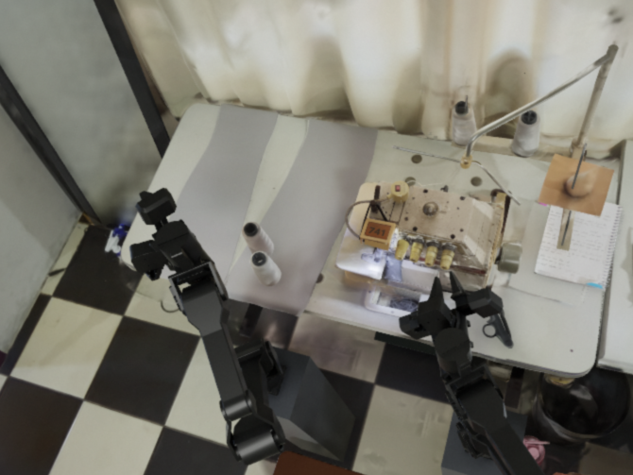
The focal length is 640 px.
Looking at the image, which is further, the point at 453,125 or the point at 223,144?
the point at 223,144

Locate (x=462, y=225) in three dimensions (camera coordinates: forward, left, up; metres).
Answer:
(1.235, -0.283, 0.024)

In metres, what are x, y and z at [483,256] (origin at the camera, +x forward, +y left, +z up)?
(1.273, -0.333, -0.038)

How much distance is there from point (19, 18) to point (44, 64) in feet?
0.514

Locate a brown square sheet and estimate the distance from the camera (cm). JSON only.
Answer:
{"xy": [588, 193], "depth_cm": 126.1}

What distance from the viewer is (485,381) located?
41.73 inches

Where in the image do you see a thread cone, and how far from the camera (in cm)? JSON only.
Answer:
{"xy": [264, 265], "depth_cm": 139.1}

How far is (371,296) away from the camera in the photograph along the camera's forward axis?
4.671 ft

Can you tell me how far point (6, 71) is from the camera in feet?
6.141

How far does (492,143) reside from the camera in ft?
4.566

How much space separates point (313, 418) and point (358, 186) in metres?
0.569

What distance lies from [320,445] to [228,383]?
75.4 cm

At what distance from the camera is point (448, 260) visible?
1228 millimetres

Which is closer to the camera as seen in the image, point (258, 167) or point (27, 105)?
point (258, 167)

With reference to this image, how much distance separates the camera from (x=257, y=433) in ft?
3.374

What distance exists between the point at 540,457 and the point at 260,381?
0.929m

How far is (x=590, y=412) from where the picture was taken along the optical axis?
1.935 metres

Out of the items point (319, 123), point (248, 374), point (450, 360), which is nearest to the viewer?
point (450, 360)

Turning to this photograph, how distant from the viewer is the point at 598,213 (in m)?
1.237

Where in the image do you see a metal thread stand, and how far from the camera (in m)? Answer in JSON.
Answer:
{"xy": [488, 145], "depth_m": 1.391}
